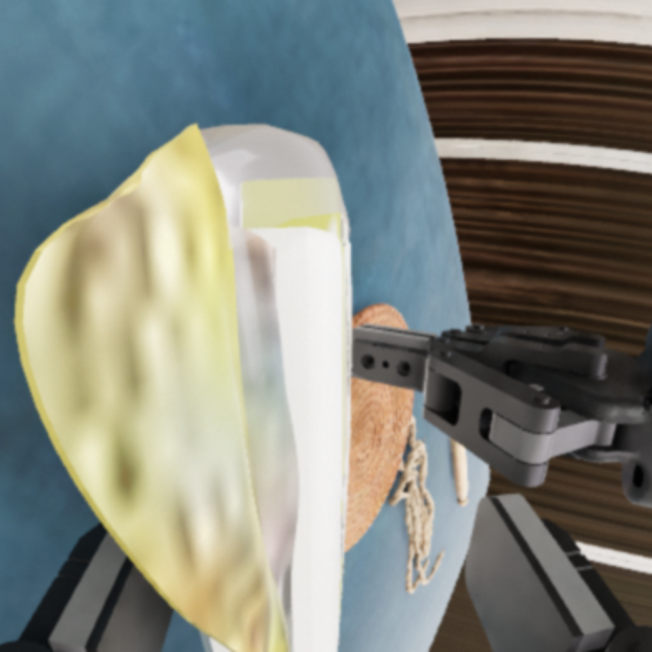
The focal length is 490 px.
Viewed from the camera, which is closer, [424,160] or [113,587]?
[113,587]

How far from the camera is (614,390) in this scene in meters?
0.139

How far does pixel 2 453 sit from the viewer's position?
3.95 inches

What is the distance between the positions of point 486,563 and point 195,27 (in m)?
0.169

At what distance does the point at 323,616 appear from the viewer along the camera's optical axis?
0.062 meters

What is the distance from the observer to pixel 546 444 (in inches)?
4.82

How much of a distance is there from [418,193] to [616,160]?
736mm

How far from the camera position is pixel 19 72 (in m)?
0.091

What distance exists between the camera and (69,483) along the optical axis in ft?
0.390

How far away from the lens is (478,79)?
2.044 ft

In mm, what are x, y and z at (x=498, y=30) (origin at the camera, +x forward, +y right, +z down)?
(462, 197, -337)

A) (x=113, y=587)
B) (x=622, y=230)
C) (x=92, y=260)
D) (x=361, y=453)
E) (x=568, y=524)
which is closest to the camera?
(x=92, y=260)

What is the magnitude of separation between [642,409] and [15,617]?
19.8 centimetres

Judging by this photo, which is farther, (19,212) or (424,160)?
(424,160)

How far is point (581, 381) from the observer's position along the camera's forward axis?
14.6 centimetres

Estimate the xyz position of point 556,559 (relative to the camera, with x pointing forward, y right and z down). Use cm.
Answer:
(6.0, 3.4, 3.3)

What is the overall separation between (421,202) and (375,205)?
0.079 metres
